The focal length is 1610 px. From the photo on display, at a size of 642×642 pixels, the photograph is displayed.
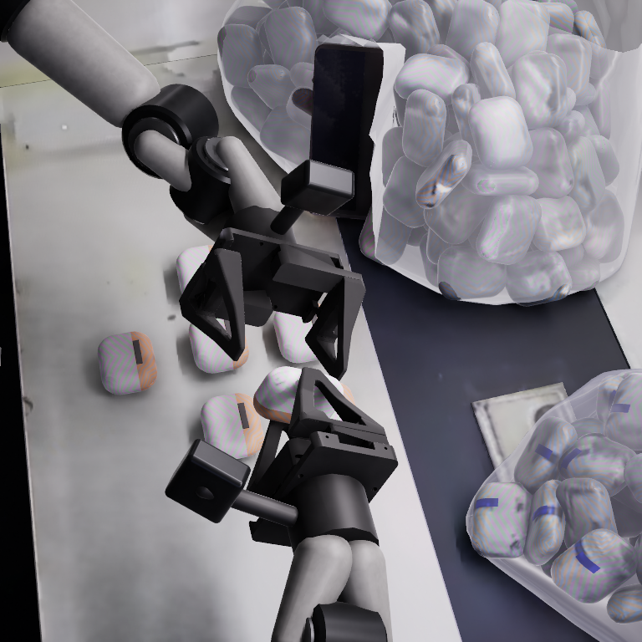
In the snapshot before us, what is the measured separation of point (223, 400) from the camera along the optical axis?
4.271 feet

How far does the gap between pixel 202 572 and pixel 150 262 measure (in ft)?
1.126

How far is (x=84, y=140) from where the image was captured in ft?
5.155

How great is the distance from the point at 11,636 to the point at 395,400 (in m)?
0.935

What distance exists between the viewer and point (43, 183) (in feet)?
5.019

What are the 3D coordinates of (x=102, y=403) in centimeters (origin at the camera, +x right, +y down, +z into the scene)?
(-18.1, 6.8, 133.4)

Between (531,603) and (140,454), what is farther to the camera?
(140,454)

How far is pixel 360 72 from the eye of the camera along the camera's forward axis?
1424 mm

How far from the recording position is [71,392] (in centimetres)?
134.4

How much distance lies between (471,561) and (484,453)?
10.5 cm

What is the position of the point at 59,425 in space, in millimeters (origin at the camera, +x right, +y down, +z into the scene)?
(-214, 86, 1319)

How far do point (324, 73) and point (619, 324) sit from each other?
1.115 feet

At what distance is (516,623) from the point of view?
3.842 ft

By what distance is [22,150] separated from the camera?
156.5cm

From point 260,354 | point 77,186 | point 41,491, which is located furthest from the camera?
point 77,186

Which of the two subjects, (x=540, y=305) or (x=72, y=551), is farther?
(x=540, y=305)

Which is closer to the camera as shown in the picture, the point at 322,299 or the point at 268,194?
the point at 268,194

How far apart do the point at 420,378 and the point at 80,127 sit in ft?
1.537

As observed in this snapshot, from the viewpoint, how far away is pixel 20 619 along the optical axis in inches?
81.96

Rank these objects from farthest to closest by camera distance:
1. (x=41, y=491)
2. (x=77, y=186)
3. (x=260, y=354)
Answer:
(x=77, y=186) > (x=260, y=354) > (x=41, y=491)

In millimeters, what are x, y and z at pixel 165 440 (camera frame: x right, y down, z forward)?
(-126, 96, 1303)

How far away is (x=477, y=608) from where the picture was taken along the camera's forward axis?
3.875 ft

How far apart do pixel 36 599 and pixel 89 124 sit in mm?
772
